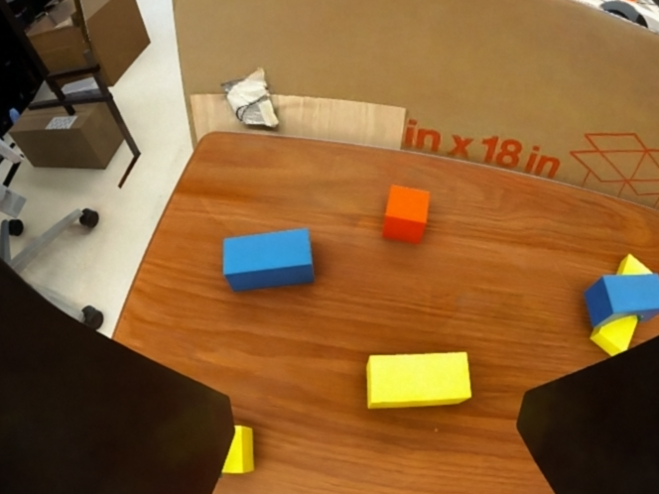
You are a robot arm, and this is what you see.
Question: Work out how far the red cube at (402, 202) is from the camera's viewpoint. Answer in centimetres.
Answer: ~28.3 centimetres

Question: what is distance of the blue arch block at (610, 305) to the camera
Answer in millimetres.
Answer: ~223 millimetres

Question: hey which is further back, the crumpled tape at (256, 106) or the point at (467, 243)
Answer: the crumpled tape at (256, 106)

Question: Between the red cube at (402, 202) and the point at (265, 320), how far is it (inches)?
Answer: ~5.0 inches

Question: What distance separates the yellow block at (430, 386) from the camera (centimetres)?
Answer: ~21.7 centimetres

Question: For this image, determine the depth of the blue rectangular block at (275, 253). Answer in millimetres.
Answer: ~266 millimetres

